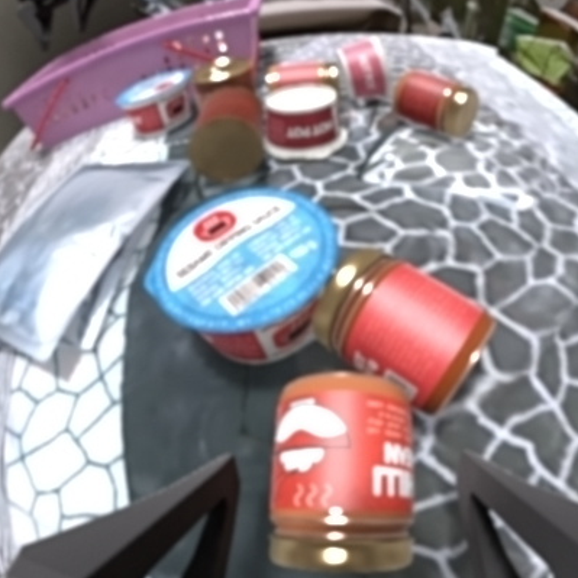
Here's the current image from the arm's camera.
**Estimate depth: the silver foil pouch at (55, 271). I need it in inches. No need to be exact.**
8 in.

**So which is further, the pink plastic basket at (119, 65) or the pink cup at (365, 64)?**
The pink plastic basket.

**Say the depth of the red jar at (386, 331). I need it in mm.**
123 mm.

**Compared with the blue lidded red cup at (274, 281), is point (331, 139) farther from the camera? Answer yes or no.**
Yes.

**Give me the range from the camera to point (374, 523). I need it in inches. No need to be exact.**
3 in.

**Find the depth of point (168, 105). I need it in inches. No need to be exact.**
13 in.

